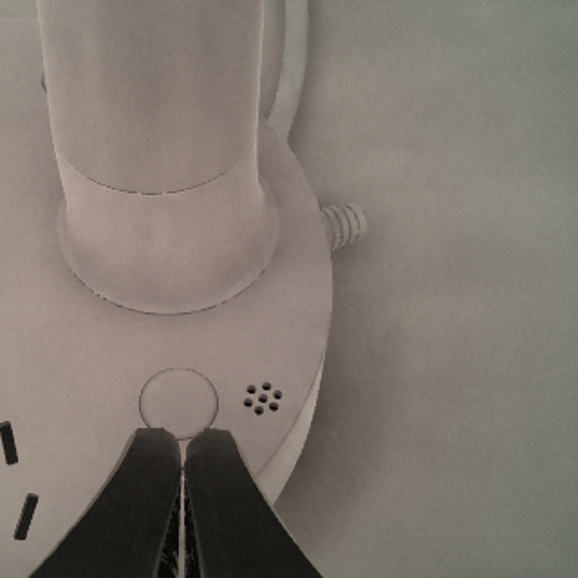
[request] Quick check: fingertips to the white power cord at pixel (289, 103), along the approach axis, how far? Tell me briefly.
[reply] The white power cord at pixel (289, 103): 145 mm.
[request] Quick check: fingertips to point (11, 577), along the approach axis, how far? Tell me briefly.
[reply] Point (11, 577): 22 mm.
[request] Quick check: fingertips to point (494, 497), along the approach axis, how far? Tell me briefly.
[reply] Point (494, 497): 63 mm.
